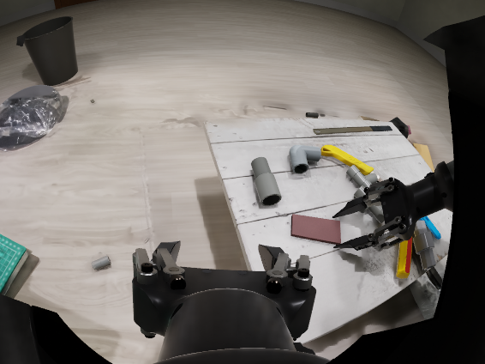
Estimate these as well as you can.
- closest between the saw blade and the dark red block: dark red block
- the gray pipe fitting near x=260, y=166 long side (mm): 81
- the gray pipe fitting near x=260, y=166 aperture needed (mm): 32
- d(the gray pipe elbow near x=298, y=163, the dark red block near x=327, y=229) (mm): 123
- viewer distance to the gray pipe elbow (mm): 423
